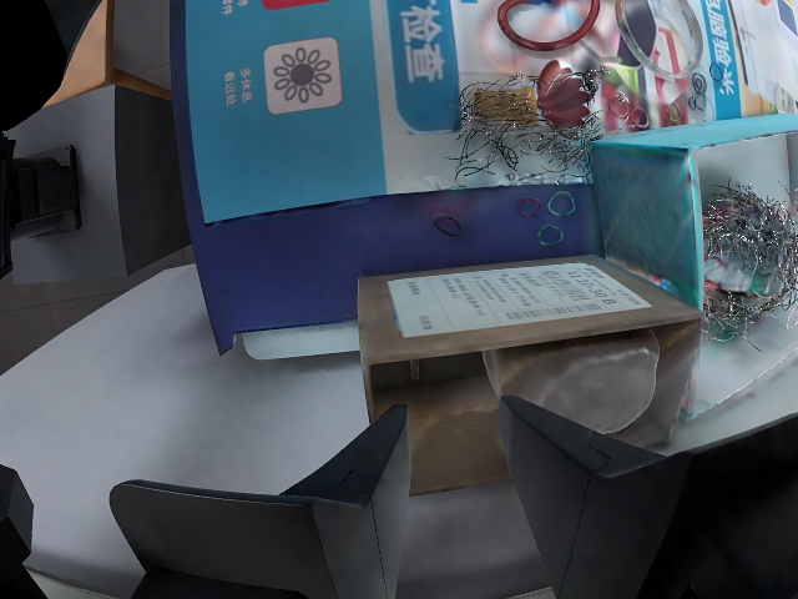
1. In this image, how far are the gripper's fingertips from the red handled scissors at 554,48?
The gap is 23.8 centimeters.
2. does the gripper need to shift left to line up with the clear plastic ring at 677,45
No
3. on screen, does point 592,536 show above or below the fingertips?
Point 592,536 appears below the fingertips in the image.
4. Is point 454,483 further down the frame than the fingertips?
Yes.
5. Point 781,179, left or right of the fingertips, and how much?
About 36.4 centimeters right.
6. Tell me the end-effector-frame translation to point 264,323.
Go 11.3 centimeters left, 1.9 centimeters down and 15.7 centimeters forward.
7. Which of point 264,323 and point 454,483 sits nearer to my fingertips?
point 454,483
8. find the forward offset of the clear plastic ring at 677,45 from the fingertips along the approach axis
15.8 centimeters ahead.
